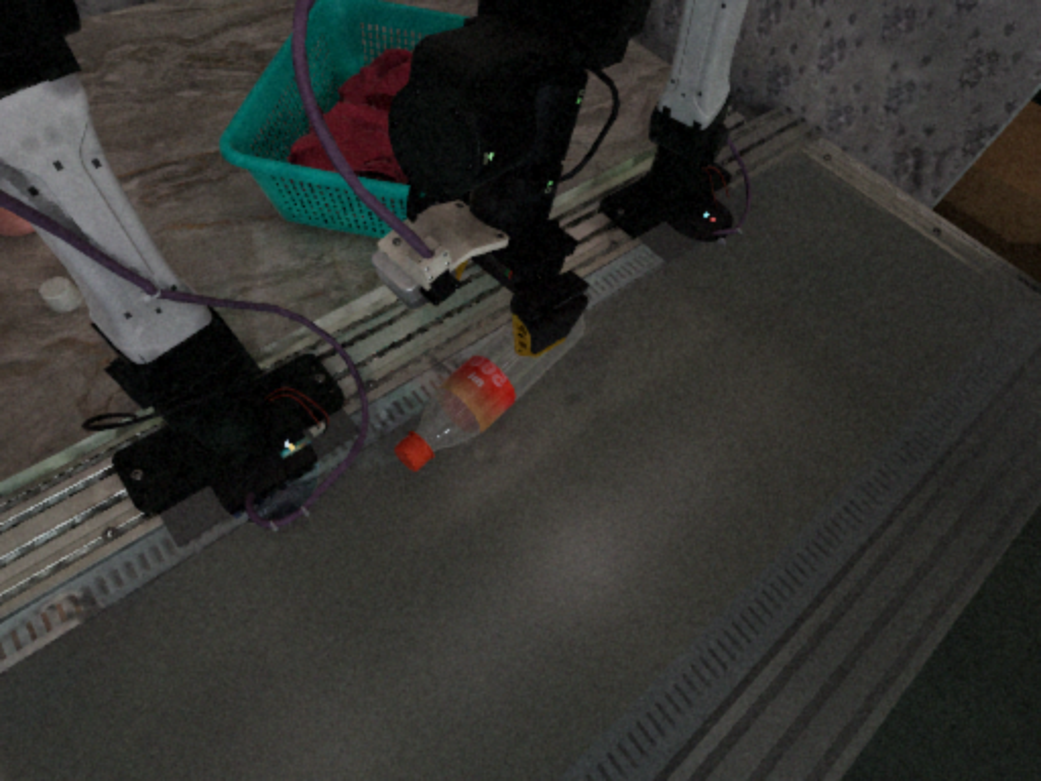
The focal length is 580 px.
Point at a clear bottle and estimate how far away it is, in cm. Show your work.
Location: (466, 415)
Edge pixels: (477, 350), (520, 395)
Apparent span = √((520 − 477)² + (395 − 350)²) = 62 px
Real span ≈ 6.0 cm
Distance from the camera = focal length × real span ÷ apparent span = 580 × 6.0 ÷ 62 = 56.1 cm
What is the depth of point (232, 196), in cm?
71.3
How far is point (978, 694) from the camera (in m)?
1.24
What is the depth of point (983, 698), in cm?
123.2
